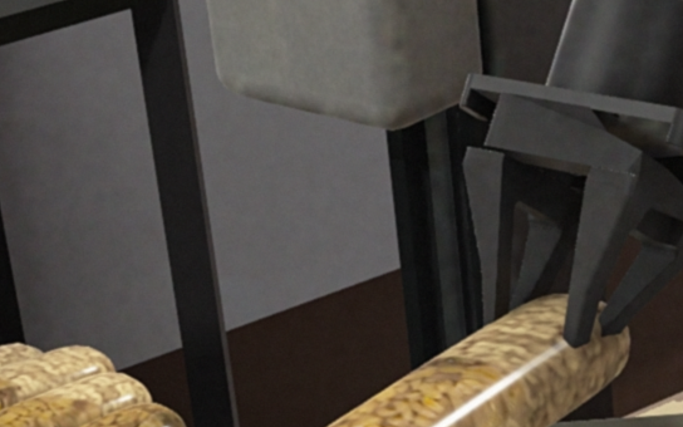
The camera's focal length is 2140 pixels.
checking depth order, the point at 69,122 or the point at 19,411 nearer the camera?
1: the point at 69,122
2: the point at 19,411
2
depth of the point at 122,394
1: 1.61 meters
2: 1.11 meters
2
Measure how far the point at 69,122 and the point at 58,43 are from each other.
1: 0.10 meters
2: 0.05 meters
1
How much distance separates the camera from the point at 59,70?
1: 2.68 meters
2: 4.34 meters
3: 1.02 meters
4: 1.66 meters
1
